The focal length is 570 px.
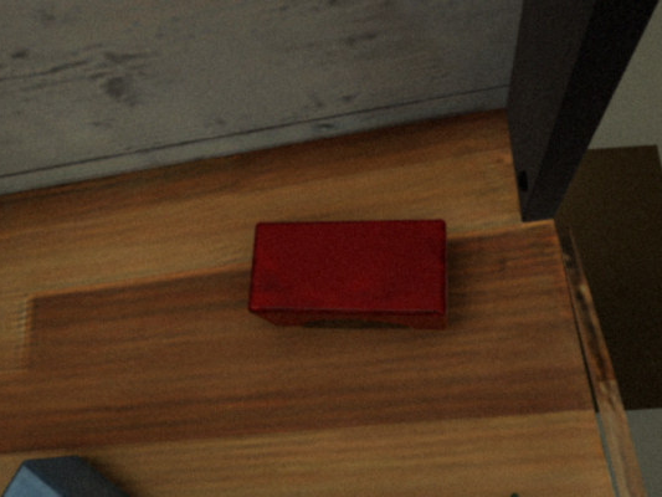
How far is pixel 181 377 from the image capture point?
0.206 meters

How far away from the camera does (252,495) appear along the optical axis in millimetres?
189

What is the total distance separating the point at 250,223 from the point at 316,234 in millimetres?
47

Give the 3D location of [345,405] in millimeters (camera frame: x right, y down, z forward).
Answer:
(5, 52, 191)

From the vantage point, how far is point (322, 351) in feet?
0.650

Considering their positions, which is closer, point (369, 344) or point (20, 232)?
point (369, 344)

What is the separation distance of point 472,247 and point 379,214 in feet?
0.114

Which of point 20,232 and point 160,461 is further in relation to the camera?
point 20,232

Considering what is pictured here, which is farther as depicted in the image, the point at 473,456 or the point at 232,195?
the point at 232,195

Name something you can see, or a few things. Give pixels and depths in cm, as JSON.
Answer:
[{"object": "red arch block", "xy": [326, 275], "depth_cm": 17.4}]

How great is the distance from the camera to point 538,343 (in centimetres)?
18.5

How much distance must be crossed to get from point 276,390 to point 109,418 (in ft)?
0.209

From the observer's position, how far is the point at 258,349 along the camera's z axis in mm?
203

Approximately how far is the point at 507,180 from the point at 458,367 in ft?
0.220

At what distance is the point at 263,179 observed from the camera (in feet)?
0.728

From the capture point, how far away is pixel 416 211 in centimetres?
20.6

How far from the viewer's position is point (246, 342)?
20.5 centimetres

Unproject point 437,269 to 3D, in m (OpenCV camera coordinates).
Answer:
(0.031, 0.006, 0.168)
